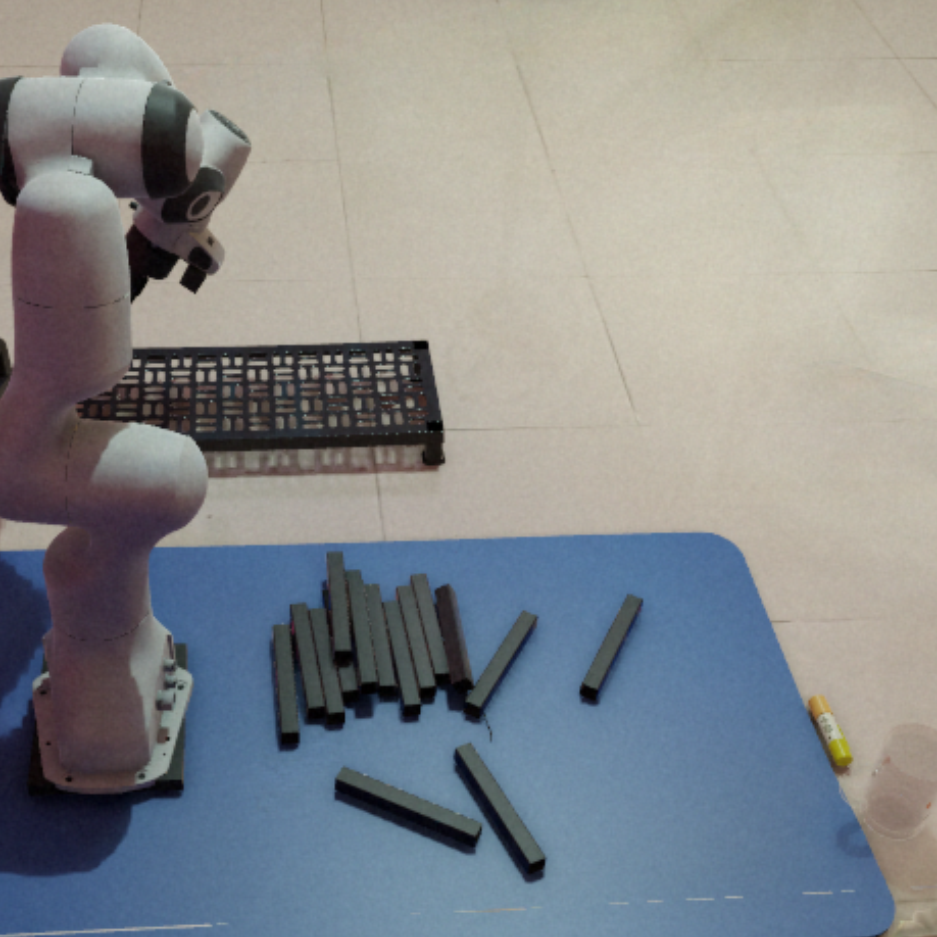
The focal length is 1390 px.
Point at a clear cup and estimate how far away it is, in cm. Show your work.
Position in the image: (915, 782)
Edge pixels: (879, 751), (935, 810)
Apparent span = sqrt((935 - 879)^2 + (810 - 751)^2) = 81 px
Physical span ≈ 8.8 cm
Depth = focal length * physical span / apparent span = 1390 * 8.8 / 81 = 151.0 cm
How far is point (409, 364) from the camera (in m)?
2.046
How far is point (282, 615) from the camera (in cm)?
175.3
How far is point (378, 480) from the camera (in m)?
1.948
